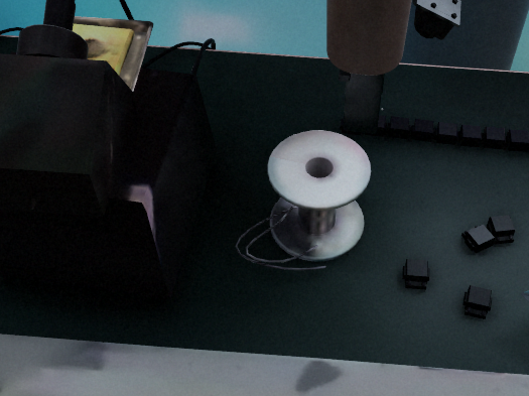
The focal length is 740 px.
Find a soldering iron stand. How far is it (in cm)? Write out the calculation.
Position in the image: (16, 154)
Opposite edges: (28, 211), (64, 28)
Size in the image = √((64 - 28)² + (211 - 28)²) = 187 px
Actual size ≈ 10.3 cm
Depth = focal length · actual size / size in the image = 740 · 10.3 / 187 = 40.8 cm
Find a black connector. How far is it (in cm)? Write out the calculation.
Position in the image: (476, 301)
Opposite edges: (473, 317), (480, 287)
Size in the image = √((480 - 473)² + (317 - 287)²) = 31 px
Actual size ≈ 2.1 cm
Depth = focal length · actual size / size in the image = 740 · 2.1 / 31 = 50.1 cm
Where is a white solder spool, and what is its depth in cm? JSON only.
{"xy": [306, 203], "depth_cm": 47.8}
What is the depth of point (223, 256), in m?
0.528
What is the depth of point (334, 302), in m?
0.508
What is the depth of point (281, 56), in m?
0.652
